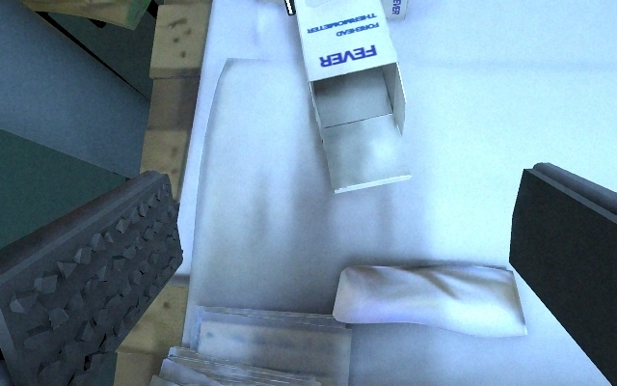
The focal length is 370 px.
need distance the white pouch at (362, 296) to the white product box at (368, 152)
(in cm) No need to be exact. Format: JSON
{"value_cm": 14}
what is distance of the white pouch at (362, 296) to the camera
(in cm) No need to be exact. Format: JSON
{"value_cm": 30}
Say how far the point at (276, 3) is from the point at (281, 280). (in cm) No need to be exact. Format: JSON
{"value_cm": 29}
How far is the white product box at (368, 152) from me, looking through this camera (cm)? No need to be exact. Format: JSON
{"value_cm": 21}
